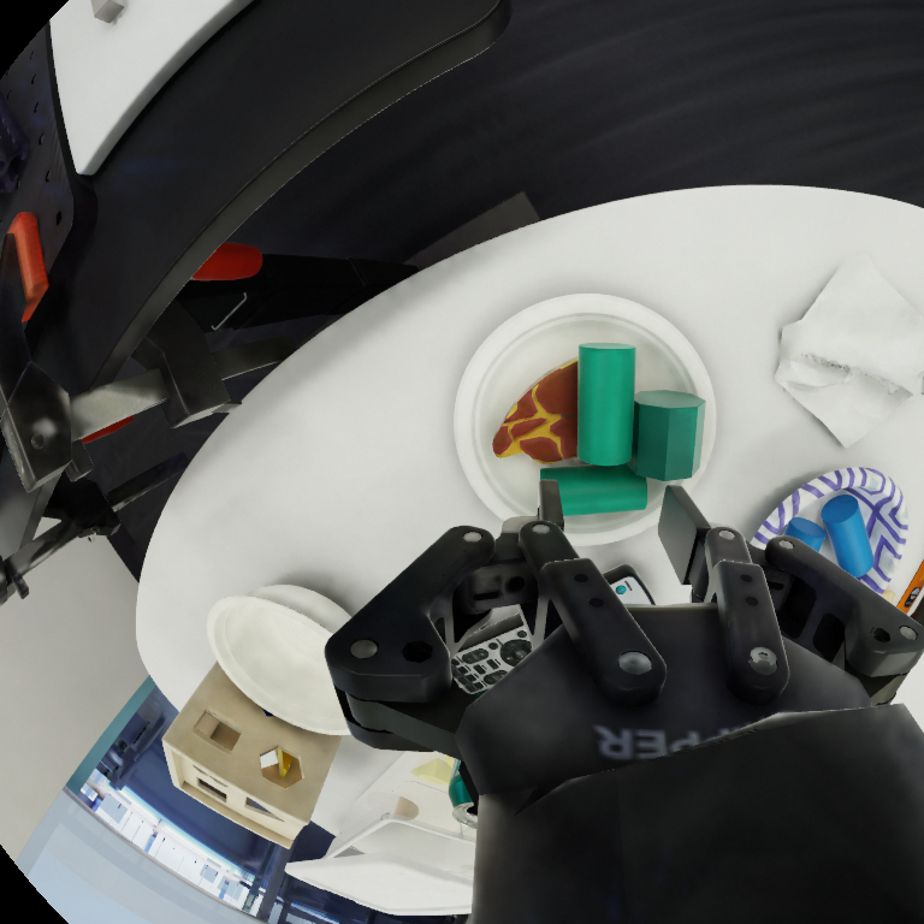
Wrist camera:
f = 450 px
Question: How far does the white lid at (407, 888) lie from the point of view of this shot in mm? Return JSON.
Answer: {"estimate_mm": 347}

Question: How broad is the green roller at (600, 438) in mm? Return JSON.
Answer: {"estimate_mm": 29}

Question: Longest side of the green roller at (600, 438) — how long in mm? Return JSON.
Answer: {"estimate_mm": 62}

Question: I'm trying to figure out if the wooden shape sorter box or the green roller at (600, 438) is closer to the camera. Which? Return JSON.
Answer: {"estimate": "green roller"}

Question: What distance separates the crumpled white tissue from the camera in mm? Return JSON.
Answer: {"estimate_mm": 204}

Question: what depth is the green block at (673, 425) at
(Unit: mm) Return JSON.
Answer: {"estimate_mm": 217}

